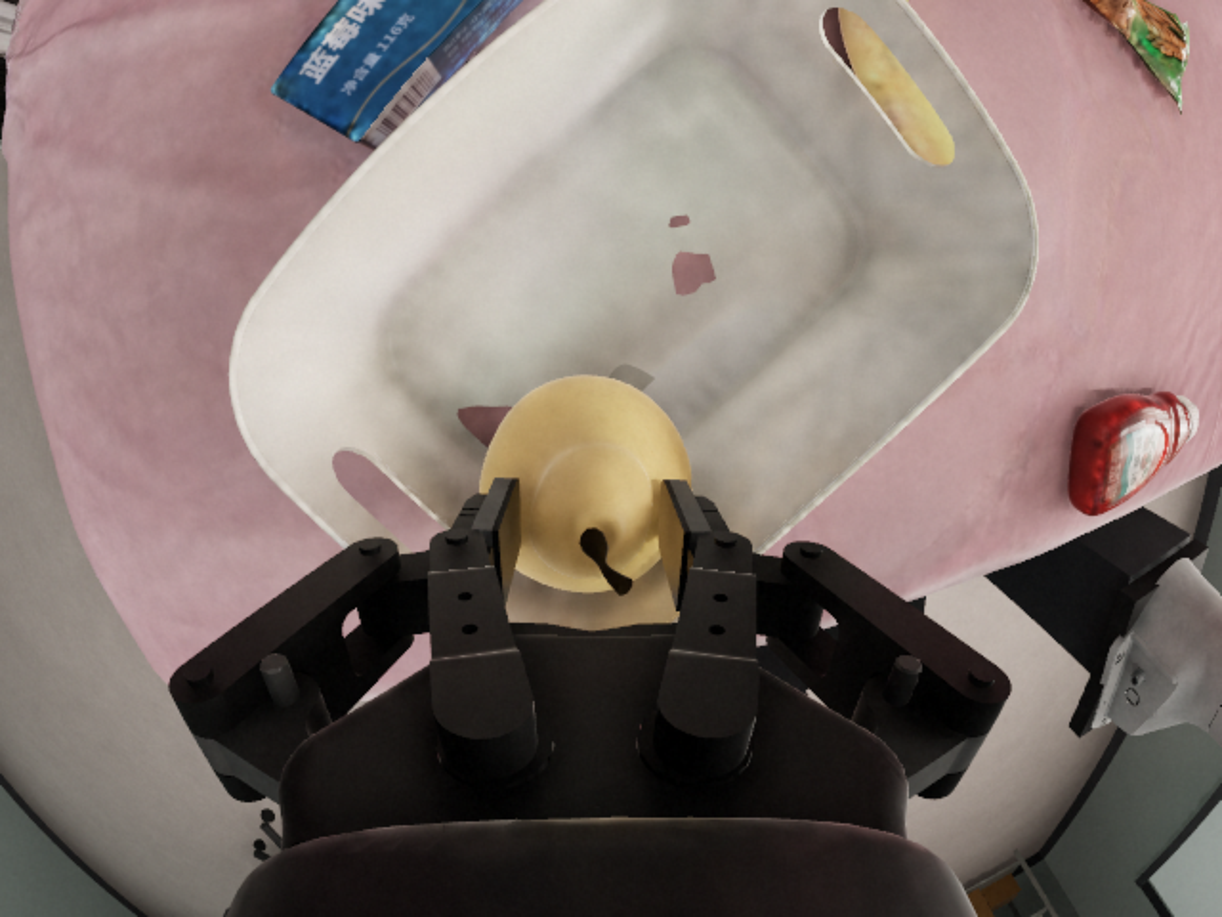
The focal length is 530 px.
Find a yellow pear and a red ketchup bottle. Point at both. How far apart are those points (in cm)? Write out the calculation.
Yellow pear: at (589, 493), depth ≈ 12.6 cm
Red ketchup bottle: at (1133, 453), depth ≈ 23.8 cm
Difference across the image ≈ 36.1 cm
Depth difference = 23.8 − 12.6 = 11.2 cm
Distance = √(difference across the image² + depth difference²) = √(36.1² + 11.2²) = 37.8 cm
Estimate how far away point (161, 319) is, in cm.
21.7
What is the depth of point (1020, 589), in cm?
52.4
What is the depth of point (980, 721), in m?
0.061
